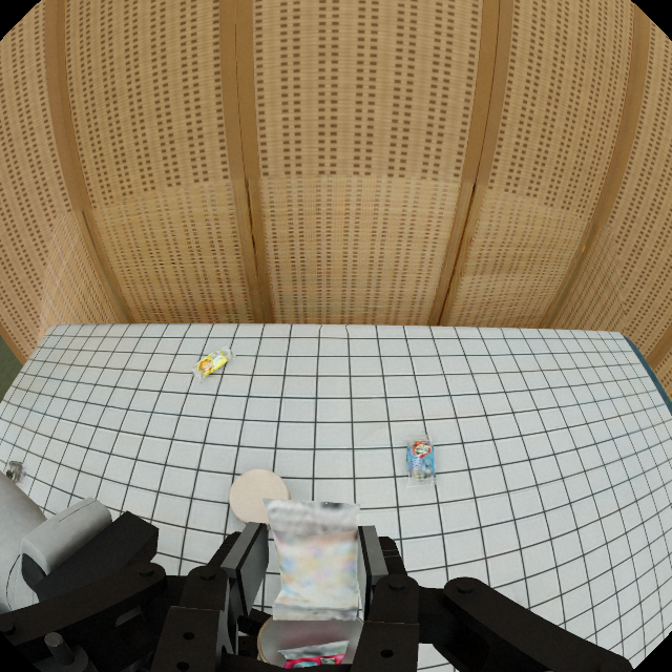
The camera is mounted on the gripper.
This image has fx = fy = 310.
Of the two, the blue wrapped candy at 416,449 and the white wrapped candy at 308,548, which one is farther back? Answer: the blue wrapped candy
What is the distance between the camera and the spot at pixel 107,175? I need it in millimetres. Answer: ~547 mm
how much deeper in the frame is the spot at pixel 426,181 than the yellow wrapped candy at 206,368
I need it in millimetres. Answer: ~146 mm
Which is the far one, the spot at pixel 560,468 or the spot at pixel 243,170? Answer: the spot at pixel 243,170
